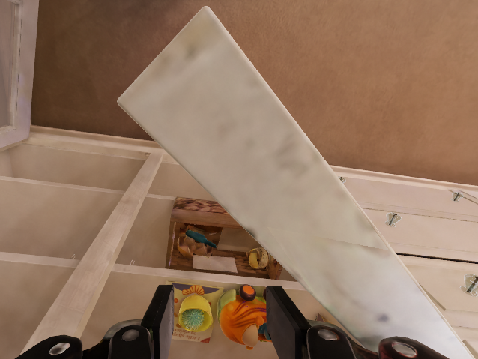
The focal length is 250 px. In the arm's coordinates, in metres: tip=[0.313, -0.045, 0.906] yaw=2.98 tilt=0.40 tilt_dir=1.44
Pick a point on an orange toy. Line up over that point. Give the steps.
Orange toy: at (234, 321)
Spot straight below the gripper: (203, 106)
Error right in the image ~ 0.043 m
Error up in the image ~ -0.260 m
Image right, in the arm's axes = (cos(yaw), sin(yaw)) = (cos(2.98), sin(2.98)) = (-0.987, 0.161)
Image up, in the arm's axes = (-sin(yaw), cos(yaw)) = (-0.161, -0.987)
Move = error right * image right + error up * image up = 0.043 * (-0.987, 0.161) + (-0.260) * (-0.161, -0.987) = (-0.001, 0.264) m
Goal = tip + move = (0.313, -0.045) + (-0.001, 0.264) = (0.312, 0.219) m
Distance to move = sqrt((-0.001)**2 + 0.264**2) = 0.264 m
Already lined up (within 0.02 m)? 0.264 >= 0.02, so no
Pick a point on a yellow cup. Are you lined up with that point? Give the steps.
Yellow cup: at (206, 309)
Spot straight below the gripper: (203, 106)
Error right in the image ~ -0.002 m
Error up in the image ~ -0.256 m
Image right, in the arm's axes = (cos(yaw), sin(yaw)) = (cos(2.98), sin(2.98)) = (-0.987, 0.161)
Image up, in the arm's axes = (-sin(yaw), cos(yaw)) = (-0.161, -0.987)
Move = error right * image right + error up * image up = -0.002 * (-0.987, 0.161) + (-0.256) * (-0.161, -0.987) = (0.043, 0.252) m
Goal = tip + move = (0.313, -0.045) + (0.043, 0.252) = (0.356, 0.207) m
Distance to move = sqrt(0.043**2 + 0.252**2) = 0.256 m
Lined up (within 0.02 m)? 0.256 >= 0.02, so no
